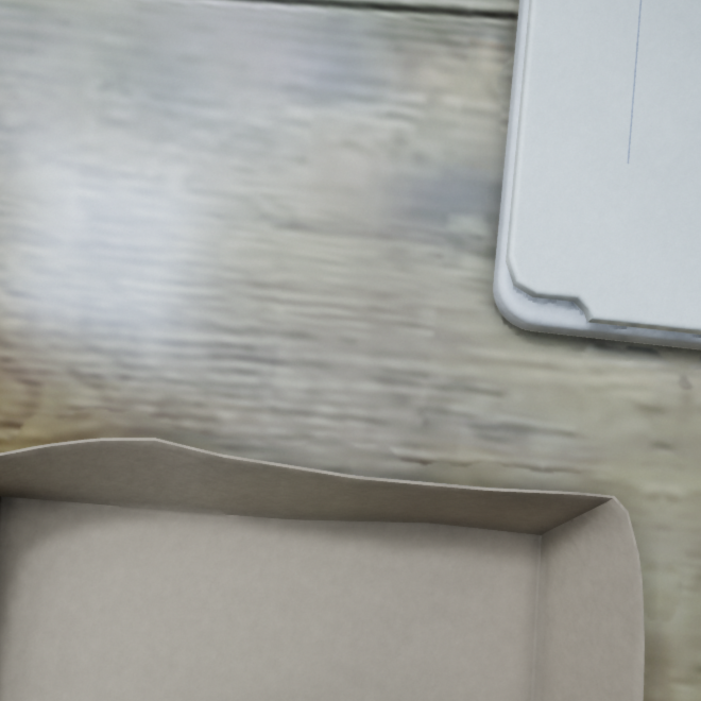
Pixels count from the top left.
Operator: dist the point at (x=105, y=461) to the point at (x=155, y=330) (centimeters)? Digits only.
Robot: 4.8
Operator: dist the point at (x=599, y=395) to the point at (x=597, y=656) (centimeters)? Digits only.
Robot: 7.2
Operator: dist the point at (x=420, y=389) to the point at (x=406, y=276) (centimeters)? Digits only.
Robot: 3.4
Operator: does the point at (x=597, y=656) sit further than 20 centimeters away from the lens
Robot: No.
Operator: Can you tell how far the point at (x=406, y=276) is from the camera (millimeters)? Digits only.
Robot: 171
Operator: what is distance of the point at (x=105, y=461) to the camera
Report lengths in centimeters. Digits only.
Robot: 12.4
